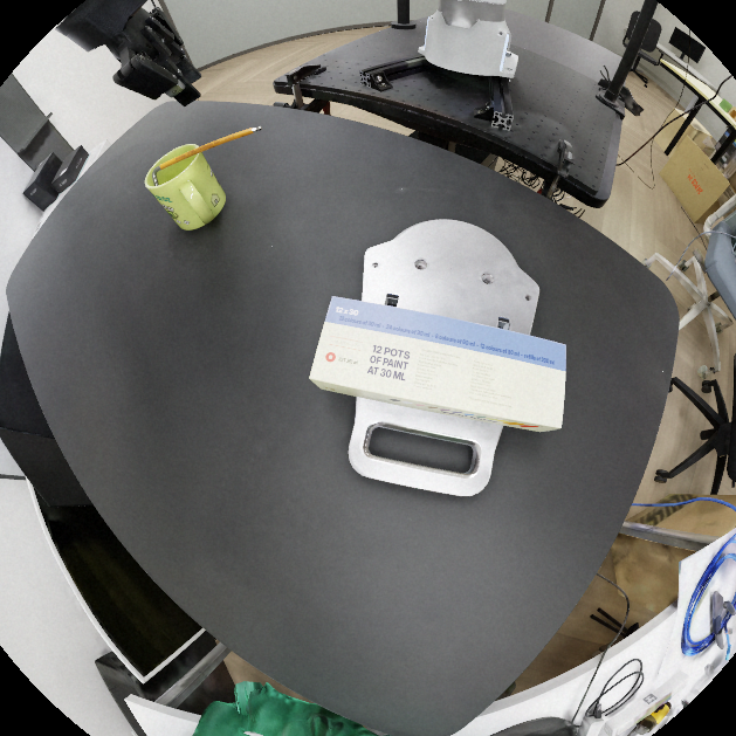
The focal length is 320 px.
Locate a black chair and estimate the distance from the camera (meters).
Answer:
[726, 433], 0.609 meters

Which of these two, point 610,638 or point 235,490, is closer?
point 235,490

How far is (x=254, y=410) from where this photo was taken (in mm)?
304

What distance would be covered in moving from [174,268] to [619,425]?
1.896ft

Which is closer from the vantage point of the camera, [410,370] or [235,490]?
[410,370]

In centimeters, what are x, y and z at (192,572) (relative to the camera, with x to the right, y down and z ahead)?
(-19.0, 22.1, 26.0)

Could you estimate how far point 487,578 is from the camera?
0.24 meters

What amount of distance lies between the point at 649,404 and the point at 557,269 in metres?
0.20

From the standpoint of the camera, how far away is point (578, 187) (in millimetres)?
345

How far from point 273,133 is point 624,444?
2.224 feet

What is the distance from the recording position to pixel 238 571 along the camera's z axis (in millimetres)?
260

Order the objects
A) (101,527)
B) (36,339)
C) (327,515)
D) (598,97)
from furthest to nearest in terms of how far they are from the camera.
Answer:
(101,527)
(598,97)
(36,339)
(327,515)

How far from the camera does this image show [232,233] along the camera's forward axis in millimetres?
368

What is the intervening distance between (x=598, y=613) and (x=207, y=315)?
1.58 meters

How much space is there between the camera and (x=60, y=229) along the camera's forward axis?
44.5 centimetres

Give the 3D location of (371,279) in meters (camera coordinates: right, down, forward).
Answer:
(0.003, -0.089, 0.310)

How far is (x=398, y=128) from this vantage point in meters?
1.46

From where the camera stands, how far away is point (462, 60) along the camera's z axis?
0.33m
